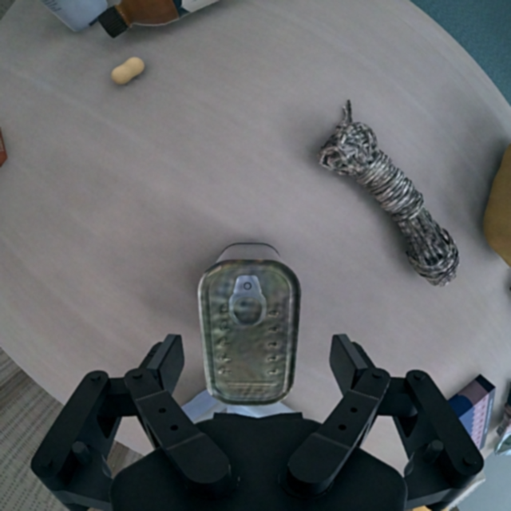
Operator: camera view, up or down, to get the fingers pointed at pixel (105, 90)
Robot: up
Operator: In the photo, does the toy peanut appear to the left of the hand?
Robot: yes
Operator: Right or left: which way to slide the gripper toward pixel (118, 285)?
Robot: left
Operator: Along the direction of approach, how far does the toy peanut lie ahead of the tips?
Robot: 6.2 cm
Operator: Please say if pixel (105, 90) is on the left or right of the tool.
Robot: left
